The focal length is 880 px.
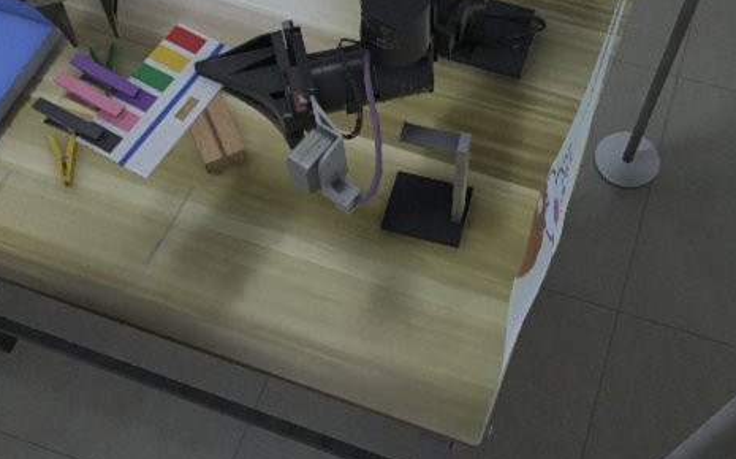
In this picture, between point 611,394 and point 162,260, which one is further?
point 611,394

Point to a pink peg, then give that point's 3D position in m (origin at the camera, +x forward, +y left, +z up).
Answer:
(86, 100), at (0.813, 0.254, 0.116)

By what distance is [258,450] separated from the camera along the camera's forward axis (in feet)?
5.347

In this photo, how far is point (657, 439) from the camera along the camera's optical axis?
159.8 centimetres

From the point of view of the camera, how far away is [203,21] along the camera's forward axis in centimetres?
113.8

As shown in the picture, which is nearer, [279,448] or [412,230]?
[412,230]

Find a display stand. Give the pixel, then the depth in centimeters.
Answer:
(442,211), 98.7 centimeters

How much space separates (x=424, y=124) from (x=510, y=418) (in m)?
0.775

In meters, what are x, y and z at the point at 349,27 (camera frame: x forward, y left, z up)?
(1.123, 0.024, 0.256)

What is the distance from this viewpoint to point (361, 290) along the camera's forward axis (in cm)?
95.9

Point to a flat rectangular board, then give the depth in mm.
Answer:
[168, 65], 832 mm

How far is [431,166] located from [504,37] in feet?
0.657

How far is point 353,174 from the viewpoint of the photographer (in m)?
1.025

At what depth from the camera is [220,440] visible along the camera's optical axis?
5.386 ft

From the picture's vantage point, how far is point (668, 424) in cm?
160.9

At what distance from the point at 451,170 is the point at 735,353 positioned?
0.936 meters

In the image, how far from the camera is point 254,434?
1.643 m

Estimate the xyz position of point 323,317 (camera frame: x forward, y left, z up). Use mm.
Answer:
(948, 47, -94)

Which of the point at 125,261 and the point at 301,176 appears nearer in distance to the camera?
the point at 301,176

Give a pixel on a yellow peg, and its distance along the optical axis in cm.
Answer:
(72, 155), 104.0 cm

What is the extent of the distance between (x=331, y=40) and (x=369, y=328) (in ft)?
1.275
